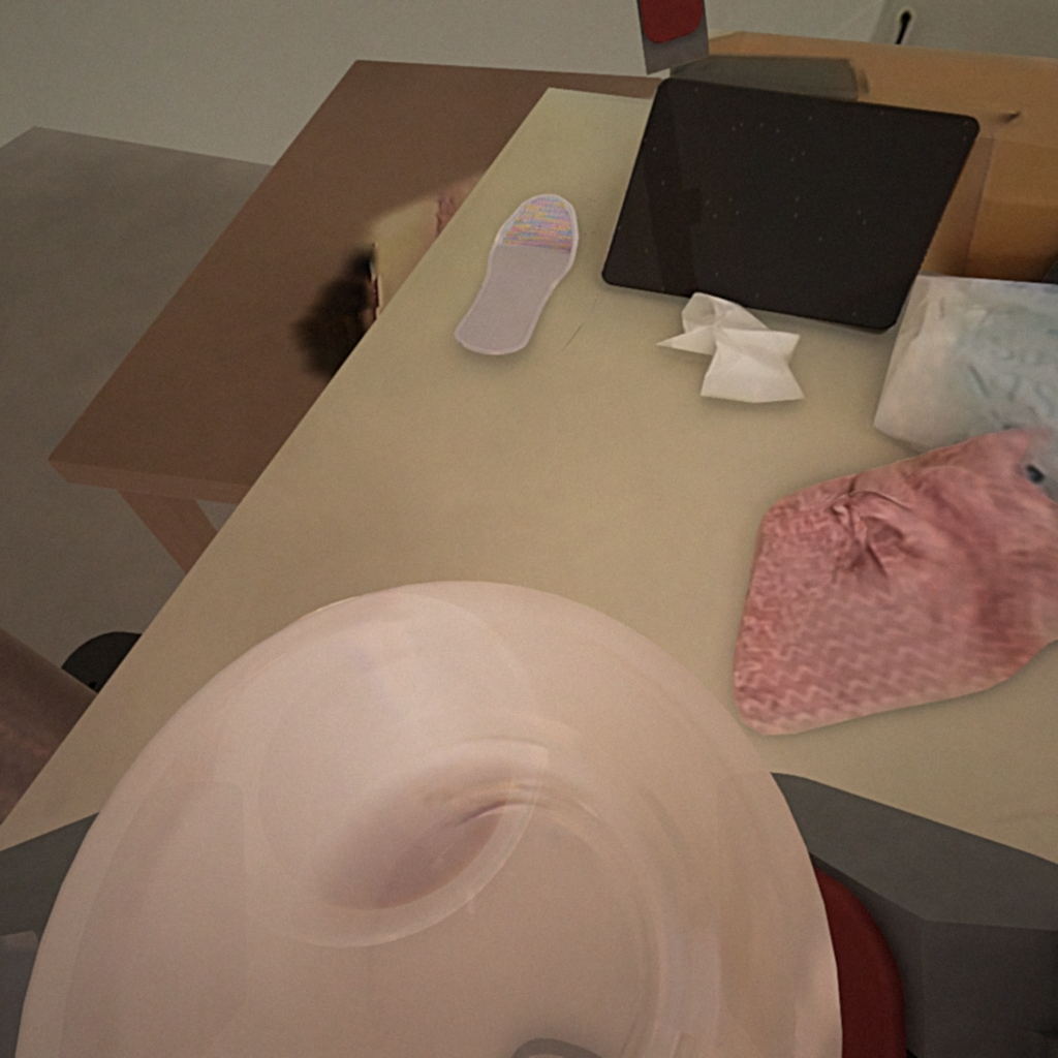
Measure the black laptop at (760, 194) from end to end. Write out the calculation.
True span ≈ 25.3 cm
Opposite edges: (631, 170), (938, 228)
Span in pixels = √((938 − 631)² + (228 − 170)²) = 312 px
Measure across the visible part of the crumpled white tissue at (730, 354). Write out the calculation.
True span ≈ 9.8 cm
Opposite edges: (684, 332), (800, 389)
Span in pixels = √((800 − 684)² + (389 − 332)²) = 129 px
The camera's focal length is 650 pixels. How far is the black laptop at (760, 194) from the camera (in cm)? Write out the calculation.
Depth = focal length × true span / span in pixels = 650 × 25.3 / 312 = 52.7 cm
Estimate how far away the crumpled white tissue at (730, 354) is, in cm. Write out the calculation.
Depth = focal length × true span / span in pixels = 650 × 9.8 / 129 = 49.4 cm
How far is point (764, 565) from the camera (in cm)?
41.1
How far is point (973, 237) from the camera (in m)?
0.564
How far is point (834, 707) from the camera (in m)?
0.358
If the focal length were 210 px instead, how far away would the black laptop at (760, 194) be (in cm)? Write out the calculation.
Depth = focal length × true span / span in pixels = 210 × 25.3 / 312 = 17.0 cm
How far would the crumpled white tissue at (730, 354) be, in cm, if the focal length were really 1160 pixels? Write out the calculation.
Depth = focal length × true span / span in pixels = 1160 × 9.8 / 129 = 88.1 cm
